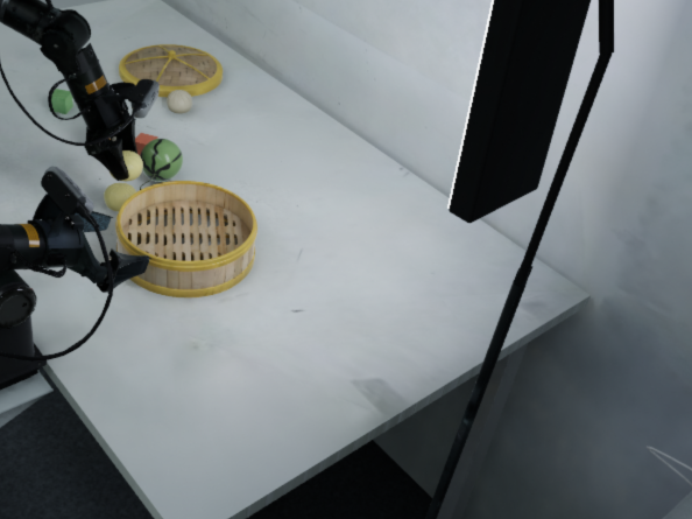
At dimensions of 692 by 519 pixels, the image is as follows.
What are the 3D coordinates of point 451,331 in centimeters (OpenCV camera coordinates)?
(16.0, 11.0, 130.3)

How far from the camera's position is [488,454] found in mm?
1773

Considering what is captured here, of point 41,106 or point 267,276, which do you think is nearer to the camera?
point 267,276

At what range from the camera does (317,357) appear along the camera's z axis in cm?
121.9

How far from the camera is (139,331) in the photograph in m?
1.206

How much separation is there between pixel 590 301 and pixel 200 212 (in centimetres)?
66.7

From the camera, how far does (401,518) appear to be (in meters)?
1.922

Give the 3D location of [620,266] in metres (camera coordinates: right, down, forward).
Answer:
(0.436, 0.011, 1.373)

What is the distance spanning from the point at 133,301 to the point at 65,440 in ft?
2.783

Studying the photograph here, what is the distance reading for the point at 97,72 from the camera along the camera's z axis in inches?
49.39

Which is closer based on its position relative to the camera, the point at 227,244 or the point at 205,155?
the point at 227,244

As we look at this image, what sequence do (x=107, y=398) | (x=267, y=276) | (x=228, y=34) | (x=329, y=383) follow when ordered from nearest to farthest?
(x=107, y=398) → (x=329, y=383) → (x=267, y=276) → (x=228, y=34)

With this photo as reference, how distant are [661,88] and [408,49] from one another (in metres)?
0.497

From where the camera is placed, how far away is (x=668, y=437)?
141.7cm

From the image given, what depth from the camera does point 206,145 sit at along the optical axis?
5.323ft

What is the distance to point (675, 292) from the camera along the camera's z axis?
4.314ft

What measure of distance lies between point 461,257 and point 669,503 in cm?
53.9
